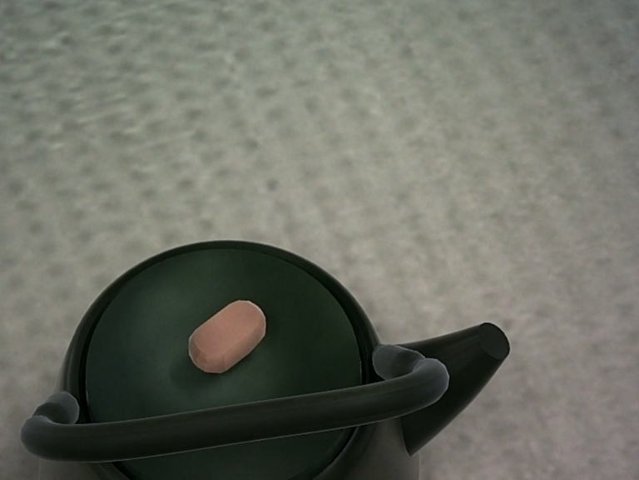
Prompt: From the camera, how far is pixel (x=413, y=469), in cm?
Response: Approx. 49.9 centimeters

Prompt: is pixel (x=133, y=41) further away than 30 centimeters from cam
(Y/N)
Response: Y

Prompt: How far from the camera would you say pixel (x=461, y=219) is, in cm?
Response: Approx. 56.1 centimeters

